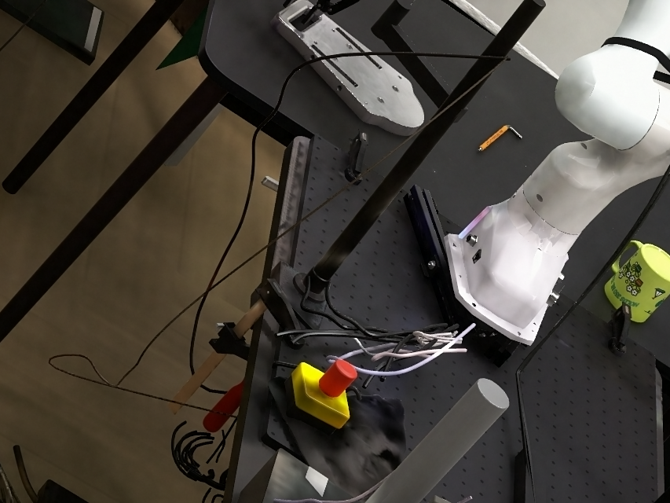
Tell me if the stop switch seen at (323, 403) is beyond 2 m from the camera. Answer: Yes
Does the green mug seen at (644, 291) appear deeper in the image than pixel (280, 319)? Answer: Yes
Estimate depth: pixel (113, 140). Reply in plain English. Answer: Relative to the camera, pixel (113, 140) sits at a depth of 6.11 m.
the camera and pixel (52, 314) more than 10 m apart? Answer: No
